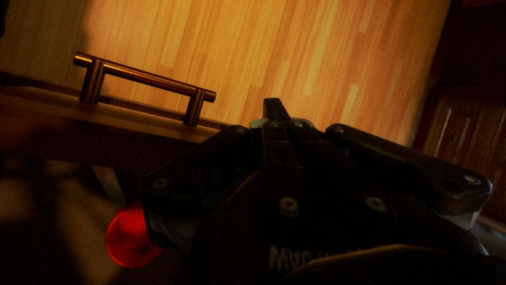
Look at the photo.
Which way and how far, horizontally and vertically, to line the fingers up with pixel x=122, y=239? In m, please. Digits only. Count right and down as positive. [-0.133, +0.149]
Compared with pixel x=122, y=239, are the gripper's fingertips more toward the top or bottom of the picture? top
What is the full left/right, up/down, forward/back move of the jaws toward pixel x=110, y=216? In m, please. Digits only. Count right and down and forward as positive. [-0.146, +0.129, +0.025]
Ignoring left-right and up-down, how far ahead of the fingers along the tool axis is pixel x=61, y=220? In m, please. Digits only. 0.012
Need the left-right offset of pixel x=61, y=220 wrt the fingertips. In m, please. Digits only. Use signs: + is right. -0.185
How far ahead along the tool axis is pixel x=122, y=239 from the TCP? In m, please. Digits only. 0.014
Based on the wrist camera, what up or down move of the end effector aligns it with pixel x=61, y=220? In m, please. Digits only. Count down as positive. +0.120
